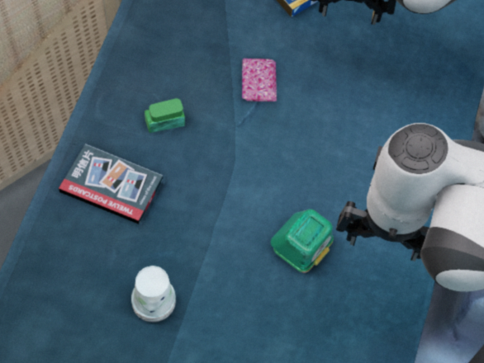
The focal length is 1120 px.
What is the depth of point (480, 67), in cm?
216.6
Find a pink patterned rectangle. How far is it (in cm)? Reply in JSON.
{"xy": [257, 74], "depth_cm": 207.8}
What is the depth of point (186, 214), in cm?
194.1
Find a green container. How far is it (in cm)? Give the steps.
Location: (302, 231)
Edge pixels: (285, 223), (324, 256)
Apparent size = sqrt((324 - 285)**2 + (256 - 223)**2) = 51 px
Actual size ~ 8.8 cm
Distance = focal length * actual size / apparent size = 1120 * 8.8 / 51 = 193.3 cm
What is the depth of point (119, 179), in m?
1.93
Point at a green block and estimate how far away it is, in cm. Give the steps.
Location: (168, 113)
Edge pixels: (145, 119), (183, 111)
Apparent size = sqrt((183 - 145)**2 + (119 - 111)**2) = 39 px
Actual size ~ 6.8 cm
Distance = focal length * actual size / apparent size = 1120 * 6.8 / 39 = 195.3 cm
